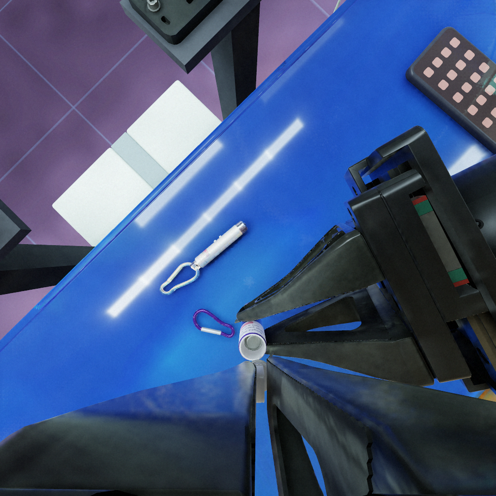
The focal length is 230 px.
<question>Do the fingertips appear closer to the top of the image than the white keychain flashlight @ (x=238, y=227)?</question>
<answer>nope</answer>
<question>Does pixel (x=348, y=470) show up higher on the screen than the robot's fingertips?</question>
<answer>nope</answer>
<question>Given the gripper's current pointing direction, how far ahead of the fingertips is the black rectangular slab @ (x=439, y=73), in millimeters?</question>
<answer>149 mm</answer>
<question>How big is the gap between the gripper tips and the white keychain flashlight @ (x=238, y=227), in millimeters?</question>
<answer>163 mm</answer>
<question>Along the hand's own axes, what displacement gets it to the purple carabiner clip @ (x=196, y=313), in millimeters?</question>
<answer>left by 58 mm, down by 18 mm, forward by 155 mm</answer>
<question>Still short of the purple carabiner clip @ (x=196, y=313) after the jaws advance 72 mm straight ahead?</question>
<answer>yep</answer>
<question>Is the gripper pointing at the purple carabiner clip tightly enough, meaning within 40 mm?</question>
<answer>nope</answer>
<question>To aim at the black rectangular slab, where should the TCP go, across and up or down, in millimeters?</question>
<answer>right by 195 mm, up by 231 mm</answer>
